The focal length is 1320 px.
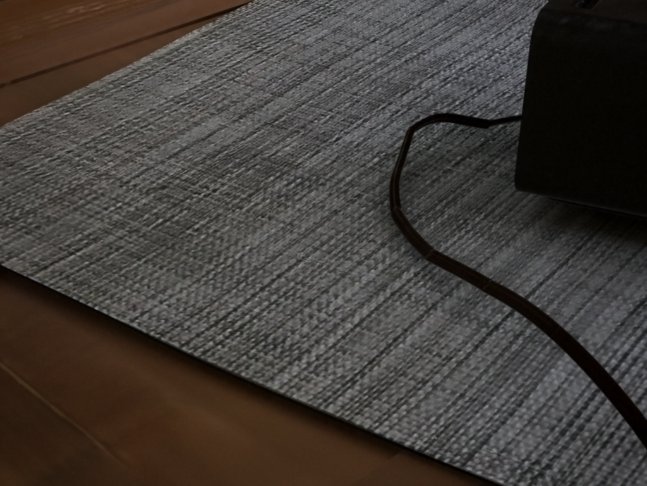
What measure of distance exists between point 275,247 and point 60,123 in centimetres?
11.5

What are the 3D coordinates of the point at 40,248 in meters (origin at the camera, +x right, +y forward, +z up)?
(-0.086, 0.401, -0.002)

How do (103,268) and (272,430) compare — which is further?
(103,268)

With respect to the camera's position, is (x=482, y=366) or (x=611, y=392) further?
(x=482, y=366)

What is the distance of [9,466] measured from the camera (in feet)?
1.052

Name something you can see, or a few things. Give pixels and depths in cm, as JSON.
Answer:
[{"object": "power cord", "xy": [513, 300], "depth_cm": 34.5}]

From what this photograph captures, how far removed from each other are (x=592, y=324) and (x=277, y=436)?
0.098m

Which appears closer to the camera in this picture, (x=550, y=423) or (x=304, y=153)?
(x=550, y=423)

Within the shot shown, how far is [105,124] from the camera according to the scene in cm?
47.7

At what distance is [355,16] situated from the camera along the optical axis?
56.8cm

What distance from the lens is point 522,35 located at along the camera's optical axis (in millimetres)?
552

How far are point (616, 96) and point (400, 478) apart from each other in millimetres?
135

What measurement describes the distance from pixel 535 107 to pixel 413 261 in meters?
0.059

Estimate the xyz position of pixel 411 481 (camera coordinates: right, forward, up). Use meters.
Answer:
(0.021, 0.316, -0.057)

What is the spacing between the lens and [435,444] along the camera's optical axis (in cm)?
32.5

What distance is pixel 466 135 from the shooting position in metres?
0.472

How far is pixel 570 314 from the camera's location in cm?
37.5

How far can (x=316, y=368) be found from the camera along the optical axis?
13.91 inches
